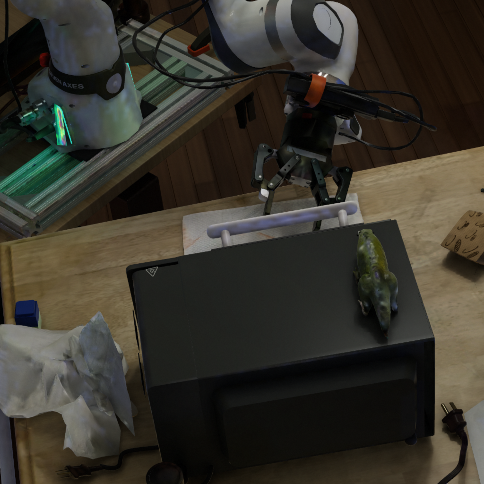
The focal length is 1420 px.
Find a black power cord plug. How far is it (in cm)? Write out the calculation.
Position in the image: (452, 418)
Edges: (442, 422), (464, 420)
Size in pixels = √((464 - 442)² + (422 - 420)²) = 22 px
True size ≈ 2.8 cm
Depth = focal length · true size / size in pixels = 1420 · 2.8 / 22 = 180.7 cm
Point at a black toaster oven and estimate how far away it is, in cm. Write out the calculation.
Position in the image: (205, 325)
Edges: (143, 364), (427, 315)
Size in pixels = √((427 - 143)² + (364 - 315)²) = 288 px
True size ≈ 34.9 cm
Depth = focal length · true size / size in pixels = 1420 · 34.9 / 288 = 172.1 cm
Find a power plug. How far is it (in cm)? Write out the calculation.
Position in the image: (74, 473)
Edges: (56, 473), (102, 470)
Size in pixels = √((102 - 56)² + (473 - 470)²) = 46 px
True size ≈ 5.9 cm
Depth = focal length · true size / size in pixels = 1420 · 5.9 / 46 = 182.1 cm
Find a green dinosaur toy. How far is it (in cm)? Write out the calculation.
Position in the image: (372, 279)
Edges: (357, 287), (396, 280)
Size in pixels = √((396 - 357)² + (287 - 280)²) = 40 px
True size ≈ 4.8 cm
Depth = focal length · true size / size in pixels = 1420 · 4.8 / 40 = 170.4 cm
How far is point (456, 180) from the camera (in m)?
2.194
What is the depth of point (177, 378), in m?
1.687
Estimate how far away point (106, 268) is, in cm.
212.7
